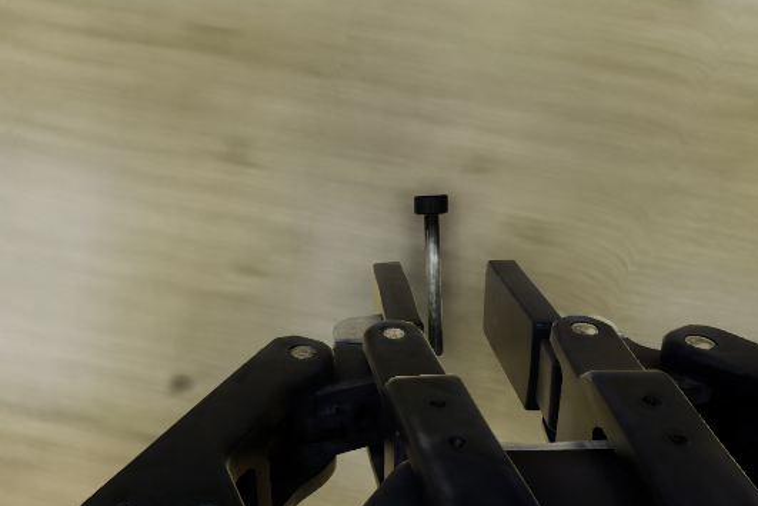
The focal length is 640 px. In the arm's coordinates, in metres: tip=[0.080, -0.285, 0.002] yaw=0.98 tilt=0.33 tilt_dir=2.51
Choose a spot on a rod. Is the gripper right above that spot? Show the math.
Rod: at (438, 203)
Going straight down, the gripper lands at: (432, 288)
Offset right in the picture ~ 0.000 m
Offset up in the picture ~ 0.024 m
Picture right, in the arm's axes = (cos(yaw), sin(yaw)) = (cos(0.98), sin(0.98)) = (0.557, 0.830)
Picture up, in the arm's axes = (-sin(yaw), cos(yaw)) = (-0.830, 0.557)
Move = offset right * picture right + offset up * picture up = 0.000 * (0.557, 0.830) + 0.024 * (-0.830, 0.557) = (-0.020, 0.013) m
Goal = tip + move = (0.080, -0.285) + (-0.020, 0.013) = (0.060, -0.272) m
Length of the move = sqrt((-0.020)**2 + 0.013**2) = 0.024 m
Lined up (within 0.02 m)? 0.024 >= 0.02, so no
